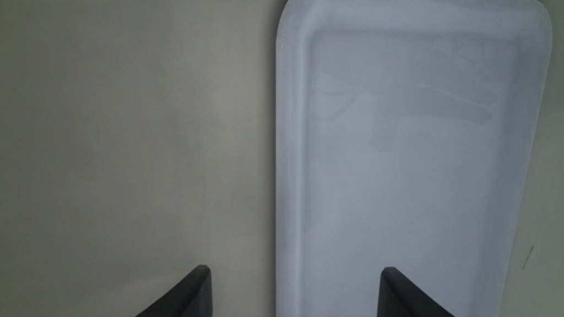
pointing line of jaws within 4 centimetres of the spot at 297,58
(yes/no) -> No
Where does the spot at 515,32 sit laterally compared with the fingertips? Measure in centimetres. Number only. Count right as positive. -> 13.1
sideways offset the spot at 416,109 vs gripper
Measure in centimetres. Number only. Positive means right. -> 6.4
Does pointing the jaws straight at the spot at 416,109 require an upward or a downward shift in the gripper camera image? -> up
